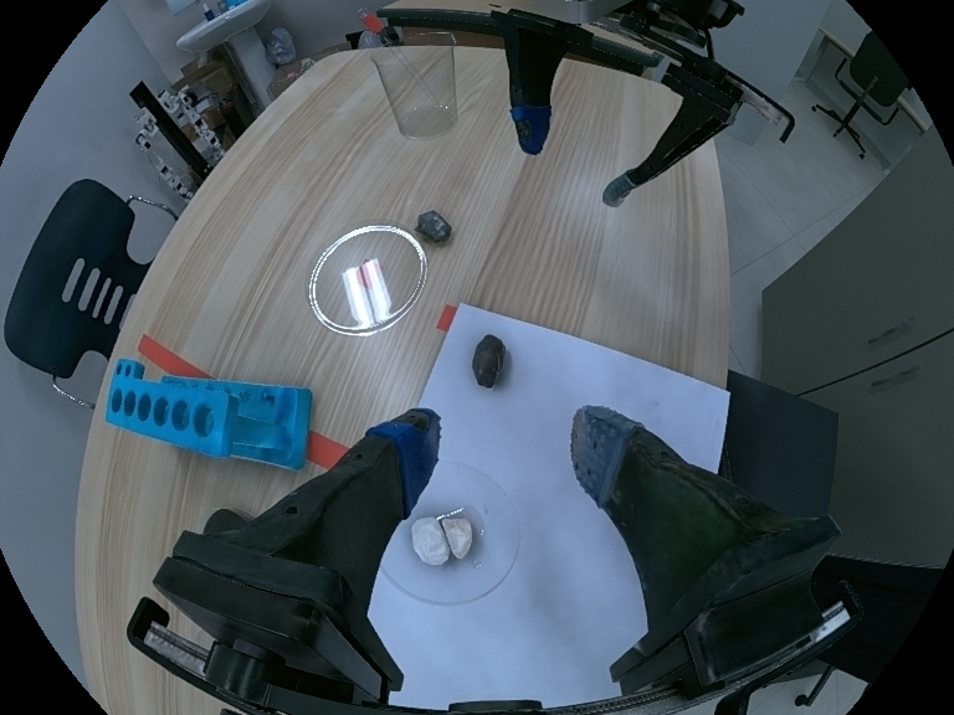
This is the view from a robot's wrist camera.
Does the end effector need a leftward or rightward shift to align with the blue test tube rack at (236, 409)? left
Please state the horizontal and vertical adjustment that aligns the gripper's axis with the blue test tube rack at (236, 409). left by 14.0 cm, down by 2.7 cm
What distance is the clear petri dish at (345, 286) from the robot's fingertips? approx. 18.5 cm
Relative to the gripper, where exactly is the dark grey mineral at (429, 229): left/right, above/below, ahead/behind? left by 4.5 cm, up by 4.2 cm, forward by 16.9 cm
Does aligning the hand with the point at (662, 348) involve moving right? yes
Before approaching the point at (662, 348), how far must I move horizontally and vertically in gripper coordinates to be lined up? right by 12.1 cm, down by 2.6 cm
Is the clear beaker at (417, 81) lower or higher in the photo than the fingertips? higher
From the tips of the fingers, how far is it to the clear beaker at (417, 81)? approx. 28.1 cm
